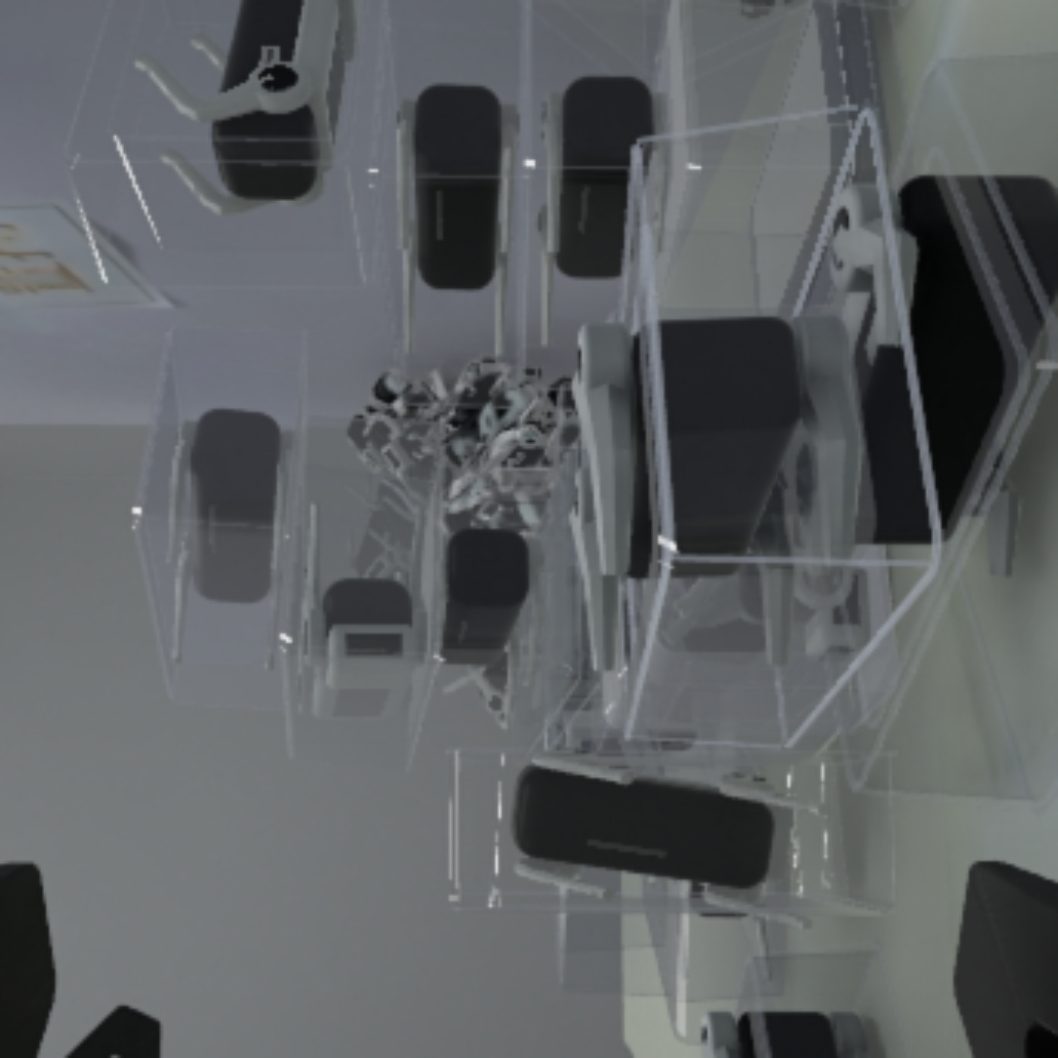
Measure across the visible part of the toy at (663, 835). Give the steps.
Actual span ≈ 15.9 cm
Edge pixels: (449, 831), (894, 841)
Span in pixels = √((894 - 449)² + (841 - 831)²) = 445 px
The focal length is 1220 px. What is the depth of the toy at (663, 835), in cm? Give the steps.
Distance = focal length · actual span / span in pixels = 1220 · 15.9 / 445 = 43.6 cm
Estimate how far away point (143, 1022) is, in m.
0.382
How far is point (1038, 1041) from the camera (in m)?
0.097
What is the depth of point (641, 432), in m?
0.275
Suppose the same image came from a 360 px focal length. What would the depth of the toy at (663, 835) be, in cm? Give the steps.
Distance = focal length · actual span / span in pixels = 360 · 15.9 / 445 = 12.9 cm
